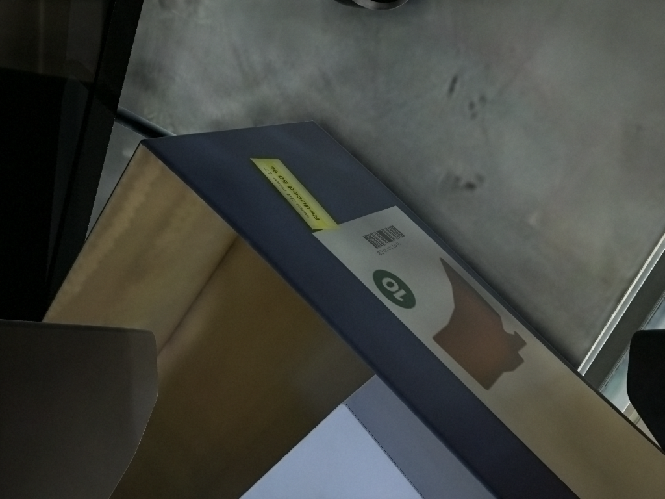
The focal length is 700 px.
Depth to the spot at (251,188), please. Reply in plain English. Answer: I'd estimate 25.1 centimeters.
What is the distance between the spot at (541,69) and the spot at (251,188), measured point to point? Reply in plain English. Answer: The distance is about 12.9 centimeters.
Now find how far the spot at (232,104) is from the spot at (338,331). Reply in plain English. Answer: My estimate is 19.6 centimeters.
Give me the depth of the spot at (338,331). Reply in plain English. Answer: Depth: 21.4 centimeters.
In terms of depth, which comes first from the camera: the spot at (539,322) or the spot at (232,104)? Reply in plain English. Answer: I'd say the spot at (539,322).
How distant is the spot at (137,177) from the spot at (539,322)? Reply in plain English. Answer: Around 17.8 centimeters, point to point.
